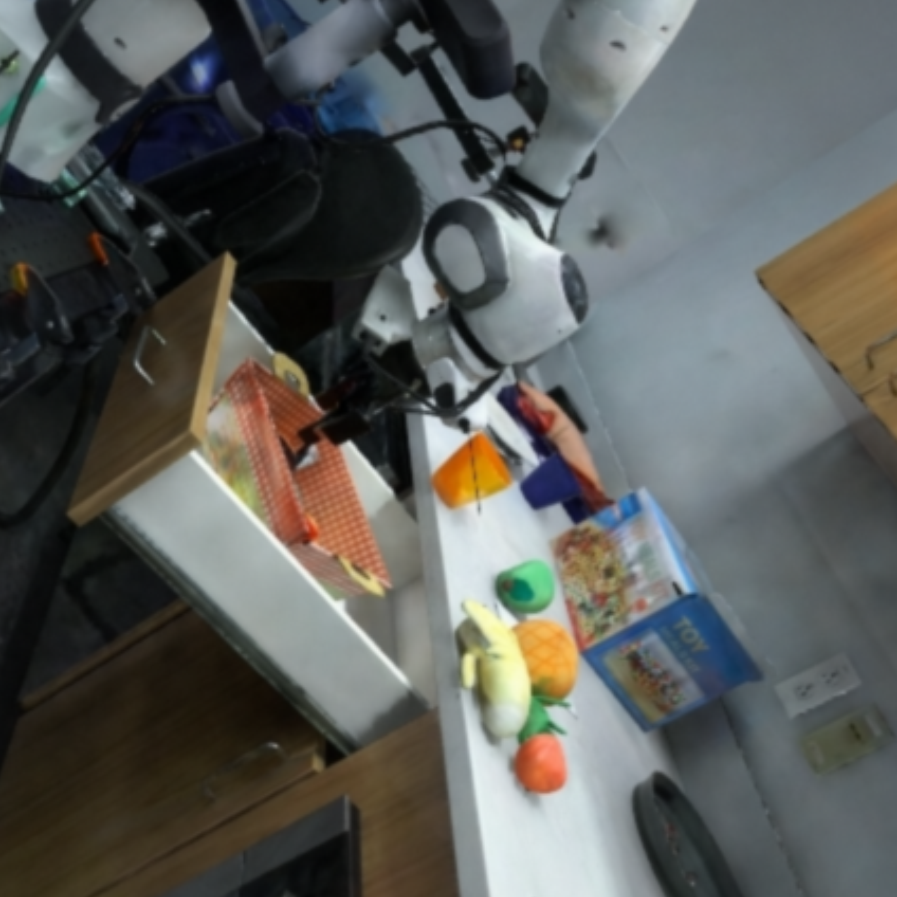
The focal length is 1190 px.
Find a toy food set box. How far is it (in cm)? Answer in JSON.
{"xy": [629, 553], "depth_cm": 176.2}
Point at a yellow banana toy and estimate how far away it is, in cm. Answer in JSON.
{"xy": [483, 665], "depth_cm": 118.5}
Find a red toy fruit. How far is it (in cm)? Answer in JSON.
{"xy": [532, 762], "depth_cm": 113.7}
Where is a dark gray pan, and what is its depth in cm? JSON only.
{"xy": [718, 883], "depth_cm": 154.8}
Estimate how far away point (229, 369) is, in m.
1.488
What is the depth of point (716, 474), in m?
2.231
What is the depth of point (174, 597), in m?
1.730
